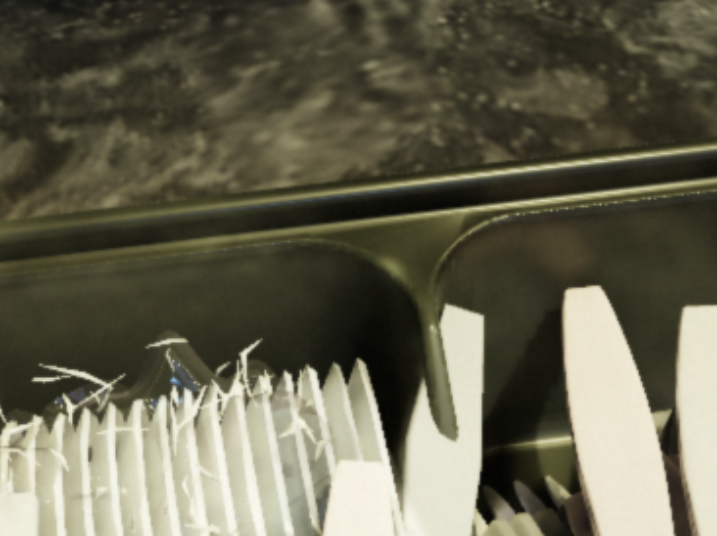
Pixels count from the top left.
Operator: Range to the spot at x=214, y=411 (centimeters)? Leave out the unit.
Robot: 20.9
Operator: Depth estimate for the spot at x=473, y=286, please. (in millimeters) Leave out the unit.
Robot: 238
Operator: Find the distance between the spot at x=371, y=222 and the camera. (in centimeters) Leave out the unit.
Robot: 23.0
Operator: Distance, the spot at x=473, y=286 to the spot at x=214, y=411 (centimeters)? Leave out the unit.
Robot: 6.0
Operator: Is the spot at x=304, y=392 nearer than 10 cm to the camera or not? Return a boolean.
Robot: false
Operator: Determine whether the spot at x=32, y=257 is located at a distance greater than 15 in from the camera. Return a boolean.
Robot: false
